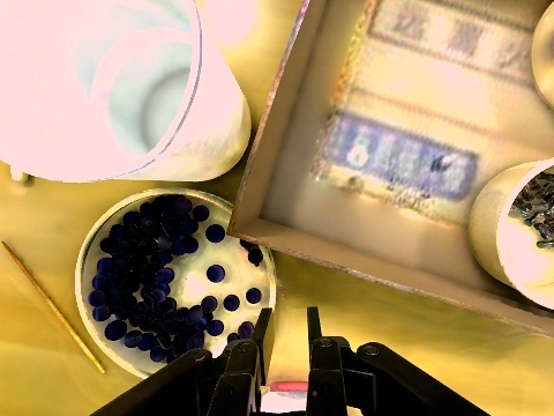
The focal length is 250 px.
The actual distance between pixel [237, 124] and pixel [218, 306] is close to 177 millimeters.
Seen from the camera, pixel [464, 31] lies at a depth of 207 millimeters.
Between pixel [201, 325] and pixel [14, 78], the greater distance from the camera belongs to pixel [201, 325].
